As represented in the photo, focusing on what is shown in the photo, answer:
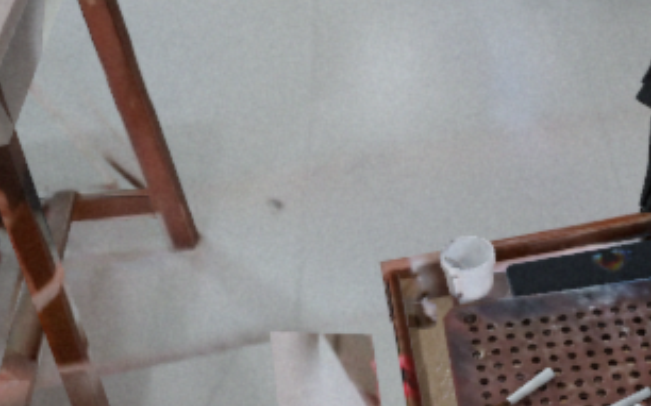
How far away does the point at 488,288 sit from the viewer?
1.099 metres

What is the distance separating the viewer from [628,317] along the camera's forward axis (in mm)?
998

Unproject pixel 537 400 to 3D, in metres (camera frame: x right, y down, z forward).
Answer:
(0.158, 0.147, 0.949)

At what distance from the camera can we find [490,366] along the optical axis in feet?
3.230

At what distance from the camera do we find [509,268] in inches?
43.07

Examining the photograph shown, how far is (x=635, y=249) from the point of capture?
1090mm

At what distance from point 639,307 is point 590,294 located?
0.041 meters

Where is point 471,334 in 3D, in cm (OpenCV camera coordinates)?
(11.6, 10.5, 101.4)

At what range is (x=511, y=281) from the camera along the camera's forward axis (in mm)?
1080

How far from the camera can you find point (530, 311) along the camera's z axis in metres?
1.022

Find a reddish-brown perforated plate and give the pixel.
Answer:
(528, 317)

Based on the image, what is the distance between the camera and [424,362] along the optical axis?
3.557ft

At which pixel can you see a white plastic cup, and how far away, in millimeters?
(464, 283), 1089 millimeters
